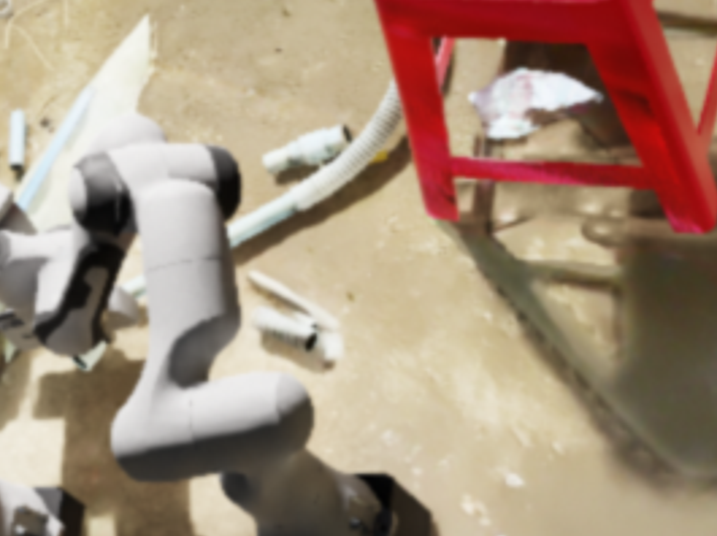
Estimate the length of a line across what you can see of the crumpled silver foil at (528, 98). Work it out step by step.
Actual size ≈ 14.3 cm
Edges: (479, 116), (578, 81)
Size in the image = √((578 − 479)² + (116 − 81)²) = 105 px
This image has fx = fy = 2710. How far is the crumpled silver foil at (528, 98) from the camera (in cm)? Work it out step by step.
Distance = focal length × actual size ÷ size in the image = 2710 × 14.3 ÷ 105 = 369.1 cm
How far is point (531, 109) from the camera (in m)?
3.713
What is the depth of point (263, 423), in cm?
315.3
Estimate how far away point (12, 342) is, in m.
3.919
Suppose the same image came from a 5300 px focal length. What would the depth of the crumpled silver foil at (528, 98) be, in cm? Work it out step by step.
Distance = focal length × actual size ÷ size in the image = 5300 × 14.3 ÷ 105 = 721.8 cm
